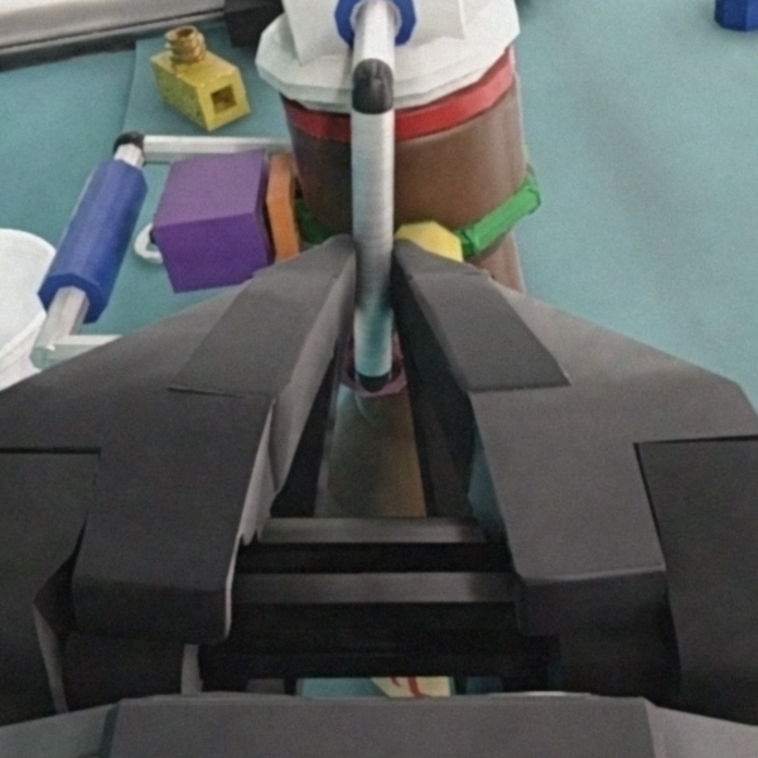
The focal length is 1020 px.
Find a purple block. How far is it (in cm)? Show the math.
Pixel: (204, 241)
Endpoints: (151, 230), (262, 214)
Span in pixels = sqrt((262 - 151)**2 + (230 - 214)**2) = 112 px
Actual span ~ 2.1 cm
Depth = focal length * actual span / span in pixels = 1020 * 2.1 / 112 = 19.1 cm
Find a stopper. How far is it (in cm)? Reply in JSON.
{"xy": [305, 48], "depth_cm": 16.6}
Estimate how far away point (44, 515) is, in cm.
7.9
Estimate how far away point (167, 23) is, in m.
0.629
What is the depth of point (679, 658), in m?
0.074
